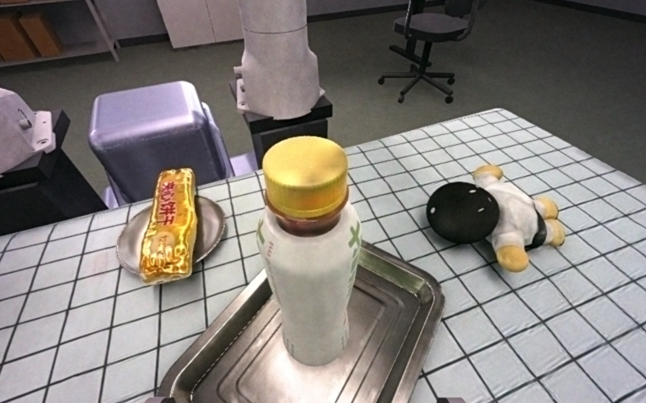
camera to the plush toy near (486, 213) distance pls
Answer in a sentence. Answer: The depth at the plush toy near (486, 213) is 31.2 centimeters.
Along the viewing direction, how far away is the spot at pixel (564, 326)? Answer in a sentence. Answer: The distance from the camera to the spot at pixel (564, 326) is 27.9 centimeters.
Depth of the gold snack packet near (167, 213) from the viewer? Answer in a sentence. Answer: Seen from the camera, the gold snack packet near (167, 213) lies at a depth of 31.5 centimeters.
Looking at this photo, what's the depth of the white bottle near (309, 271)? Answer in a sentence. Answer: The white bottle near (309, 271) sits 14.0 centimeters from the camera.
